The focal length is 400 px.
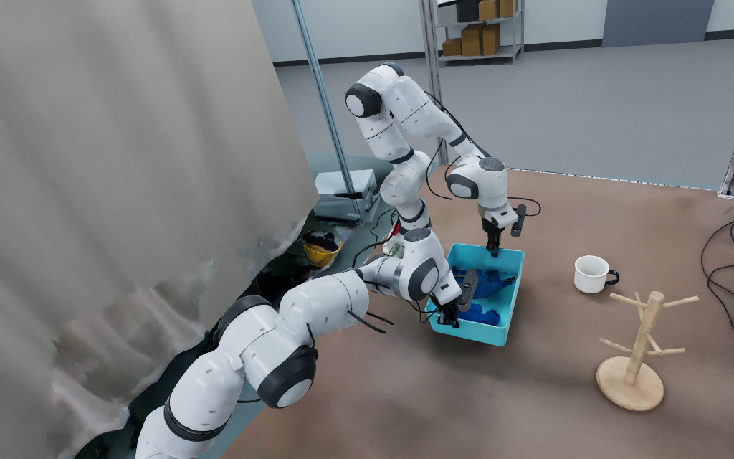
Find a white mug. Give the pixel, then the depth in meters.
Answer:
(584,277), 1.270 meters

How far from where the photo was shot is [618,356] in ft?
3.694

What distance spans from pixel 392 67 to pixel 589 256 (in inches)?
34.40

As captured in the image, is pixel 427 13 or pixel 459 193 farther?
pixel 427 13

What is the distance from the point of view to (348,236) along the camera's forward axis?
3.026 m

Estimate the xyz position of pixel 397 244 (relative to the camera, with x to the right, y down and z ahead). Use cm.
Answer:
(11.9, 6.0, 157.9)

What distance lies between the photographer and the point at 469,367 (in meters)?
1.197

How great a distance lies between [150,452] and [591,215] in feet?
5.250

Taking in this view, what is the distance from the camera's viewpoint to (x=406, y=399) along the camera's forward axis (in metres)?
1.165

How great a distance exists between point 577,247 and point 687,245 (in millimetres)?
337

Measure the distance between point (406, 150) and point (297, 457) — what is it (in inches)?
38.65

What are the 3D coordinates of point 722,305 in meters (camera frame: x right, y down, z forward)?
(1.035, 0.220, 1.175)

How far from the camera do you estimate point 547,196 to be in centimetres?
173.2

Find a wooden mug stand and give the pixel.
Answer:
(631,393)

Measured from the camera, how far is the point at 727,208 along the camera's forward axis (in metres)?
1.457

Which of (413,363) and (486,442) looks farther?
(413,363)

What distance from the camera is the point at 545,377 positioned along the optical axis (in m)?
1.124

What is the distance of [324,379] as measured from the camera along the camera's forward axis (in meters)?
1.274

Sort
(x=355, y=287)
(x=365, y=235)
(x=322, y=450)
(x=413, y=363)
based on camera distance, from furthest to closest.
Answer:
(x=365, y=235), (x=413, y=363), (x=322, y=450), (x=355, y=287)
